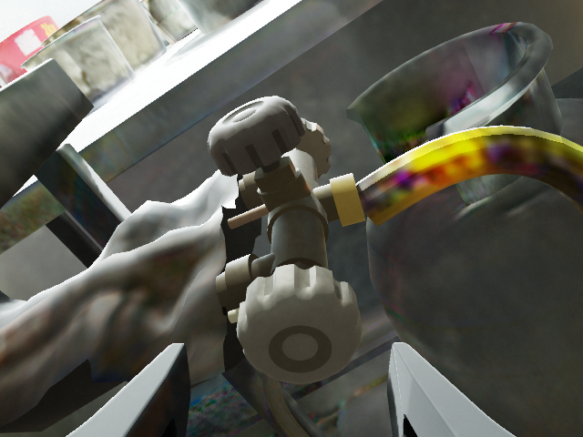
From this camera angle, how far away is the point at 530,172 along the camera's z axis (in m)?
0.156

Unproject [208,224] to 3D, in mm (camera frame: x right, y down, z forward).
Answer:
(-27, 2, 166)

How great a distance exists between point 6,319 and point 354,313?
15.6cm

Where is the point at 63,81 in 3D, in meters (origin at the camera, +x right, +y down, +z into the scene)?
(-0.165, -0.099, 0.369)

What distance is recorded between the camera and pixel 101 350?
0.143 m

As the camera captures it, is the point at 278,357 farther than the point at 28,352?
No

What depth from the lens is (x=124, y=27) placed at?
0.869 meters

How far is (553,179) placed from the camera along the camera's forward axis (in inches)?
6.17

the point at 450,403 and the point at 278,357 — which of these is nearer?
the point at 450,403

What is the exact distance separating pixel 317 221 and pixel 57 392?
9.3 cm

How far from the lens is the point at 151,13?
0.973 meters

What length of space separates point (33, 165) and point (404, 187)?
8.60 inches

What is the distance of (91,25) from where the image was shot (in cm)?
71.3

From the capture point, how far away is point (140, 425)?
7.6 centimetres

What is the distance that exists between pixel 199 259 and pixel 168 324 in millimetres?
22

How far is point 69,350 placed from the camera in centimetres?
14.9

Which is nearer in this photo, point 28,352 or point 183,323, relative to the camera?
point 183,323
